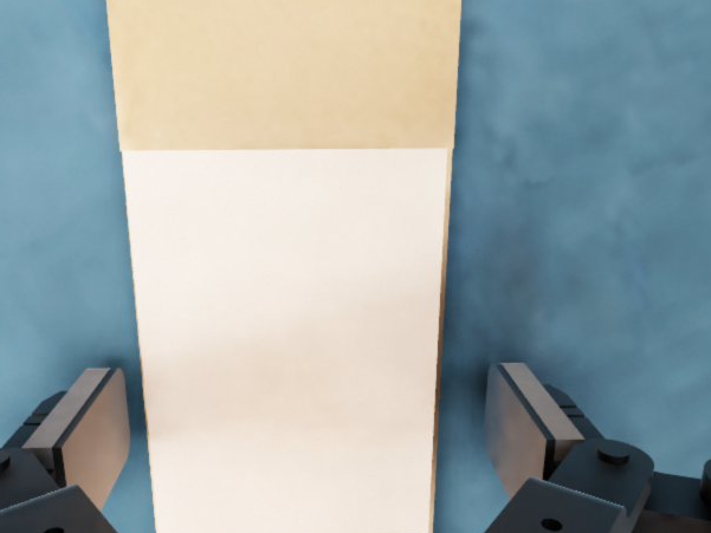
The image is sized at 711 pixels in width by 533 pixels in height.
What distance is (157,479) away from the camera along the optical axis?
0.506 ft

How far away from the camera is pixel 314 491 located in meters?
0.15

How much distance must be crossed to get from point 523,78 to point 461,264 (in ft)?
0.13

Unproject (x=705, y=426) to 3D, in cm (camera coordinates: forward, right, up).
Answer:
(16.3, 8.4, -3.9)

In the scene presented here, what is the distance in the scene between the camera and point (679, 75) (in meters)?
0.14

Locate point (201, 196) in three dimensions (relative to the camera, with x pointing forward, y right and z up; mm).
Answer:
(139, -32, 14)

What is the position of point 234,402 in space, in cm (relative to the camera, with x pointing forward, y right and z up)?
(15.0, -2.8, -3.1)

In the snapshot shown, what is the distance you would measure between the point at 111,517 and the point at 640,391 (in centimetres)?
13.1

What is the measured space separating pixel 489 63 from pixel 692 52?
4.2 cm

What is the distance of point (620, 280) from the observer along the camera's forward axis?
0.501 ft

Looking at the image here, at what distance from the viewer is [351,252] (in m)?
0.14

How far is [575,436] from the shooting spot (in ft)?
0.37

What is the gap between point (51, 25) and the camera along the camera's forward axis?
13.2cm

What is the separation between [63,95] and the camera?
135mm

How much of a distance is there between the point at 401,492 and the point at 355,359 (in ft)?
0.12

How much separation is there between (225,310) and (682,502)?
0.09 m

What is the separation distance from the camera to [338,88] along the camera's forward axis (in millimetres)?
135
